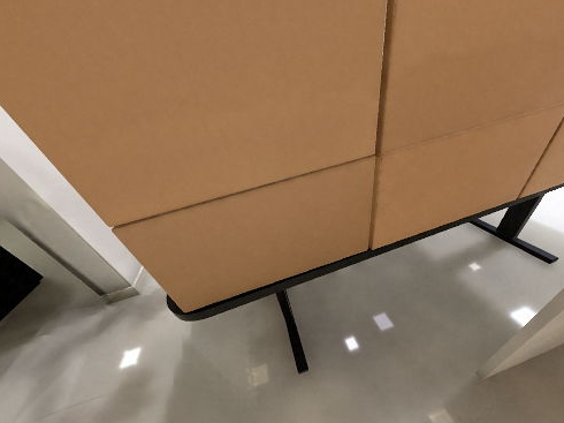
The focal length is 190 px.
Seen from the camera, the stacked brown box @ (x=242, y=256) lies further off than point (x=236, y=69) by about 118mm.
From where the picture was taken, point (x=408, y=228) is about 364mm away.
Of point (x=159, y=197) and point (x=502, y=224), the one nearer the lens is point (x=159, y=197).
The Euclidean distance from point (x=273, y=65) to the stacked brown box @ (x=242, y=256) measures 251mm.
The picture puts point (x=128, y=51) at a depth of 160mm.
